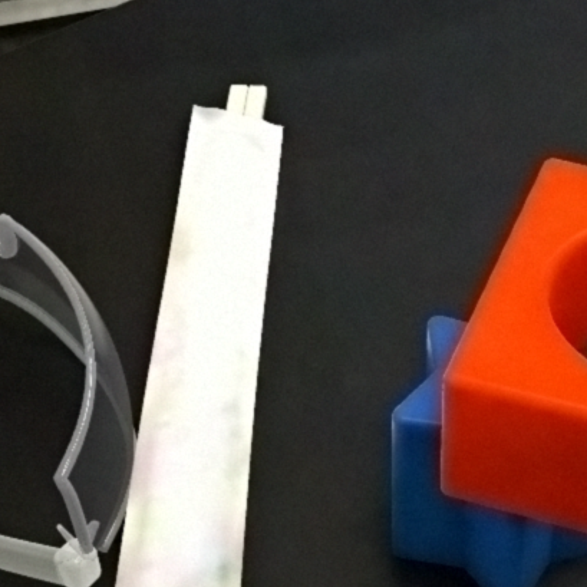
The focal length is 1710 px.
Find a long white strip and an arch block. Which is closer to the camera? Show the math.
Long white strip: at (230, 175), depth ≈ 40.5 cm
Arch block: at (510, 376), depth ≈ 27.3 cm
Comparison: 27.3 < 40.5
Answer: arch block
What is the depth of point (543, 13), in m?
0.473
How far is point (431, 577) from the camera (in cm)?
32.9
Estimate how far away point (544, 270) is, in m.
0.292
